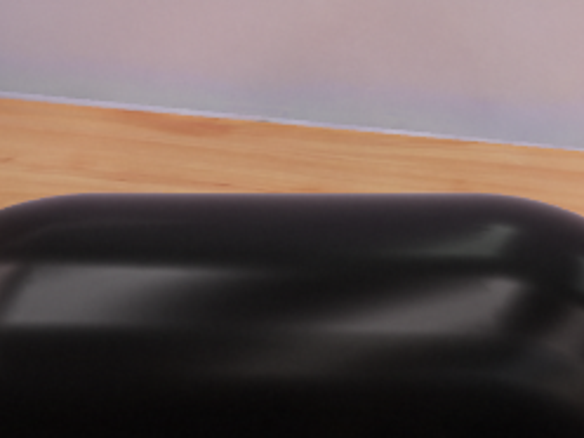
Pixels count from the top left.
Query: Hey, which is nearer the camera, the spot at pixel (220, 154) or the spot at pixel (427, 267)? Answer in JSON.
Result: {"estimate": "spot at pixel (427, 267)"}
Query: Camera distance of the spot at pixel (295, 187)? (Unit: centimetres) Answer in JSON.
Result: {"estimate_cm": 49.2}
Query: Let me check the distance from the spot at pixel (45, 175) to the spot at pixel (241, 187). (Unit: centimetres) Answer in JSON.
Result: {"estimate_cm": 14.1}
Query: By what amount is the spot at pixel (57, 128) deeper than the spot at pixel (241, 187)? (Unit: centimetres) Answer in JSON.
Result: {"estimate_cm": 11.3}
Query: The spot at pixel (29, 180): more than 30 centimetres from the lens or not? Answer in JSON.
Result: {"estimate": true}
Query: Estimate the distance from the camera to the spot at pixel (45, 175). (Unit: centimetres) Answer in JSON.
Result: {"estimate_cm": 54.7}
